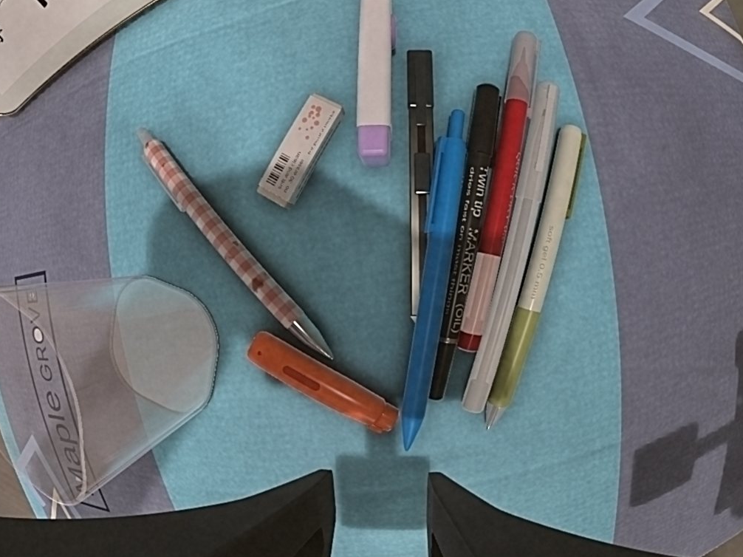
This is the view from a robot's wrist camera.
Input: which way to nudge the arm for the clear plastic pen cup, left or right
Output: left
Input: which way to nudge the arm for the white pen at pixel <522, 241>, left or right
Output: right
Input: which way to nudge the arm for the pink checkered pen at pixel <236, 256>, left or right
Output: left
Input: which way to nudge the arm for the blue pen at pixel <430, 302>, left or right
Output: right
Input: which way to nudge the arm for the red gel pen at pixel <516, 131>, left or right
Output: right
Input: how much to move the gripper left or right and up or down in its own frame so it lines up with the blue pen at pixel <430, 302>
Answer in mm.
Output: 16 right, 34 up
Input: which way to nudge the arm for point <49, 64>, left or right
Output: left
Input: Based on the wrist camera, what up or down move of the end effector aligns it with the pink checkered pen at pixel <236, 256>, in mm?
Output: 52 up
